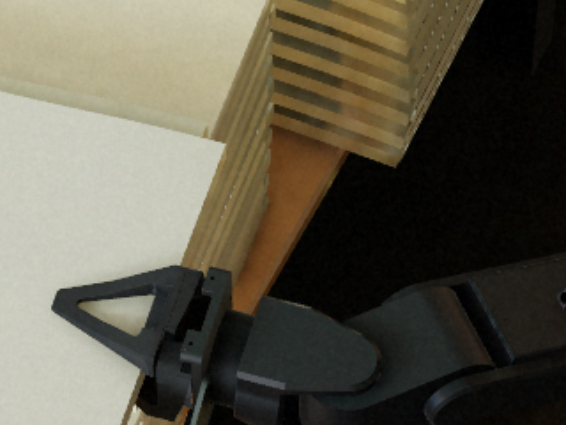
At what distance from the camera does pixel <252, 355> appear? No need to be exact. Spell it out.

Two hundred fourteen centimetres.

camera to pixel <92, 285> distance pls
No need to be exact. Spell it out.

Two hundred eighteen centimetres.

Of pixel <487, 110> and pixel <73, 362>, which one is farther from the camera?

Pixel <487, 110>.

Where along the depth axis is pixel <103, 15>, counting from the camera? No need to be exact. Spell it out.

Two hundred thirty-seven centimetres.

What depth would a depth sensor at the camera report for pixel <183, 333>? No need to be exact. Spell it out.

Two hundred twenty centimetres.

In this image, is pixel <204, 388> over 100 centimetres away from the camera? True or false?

True.

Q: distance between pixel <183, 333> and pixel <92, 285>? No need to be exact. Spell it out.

Seven centimetres.

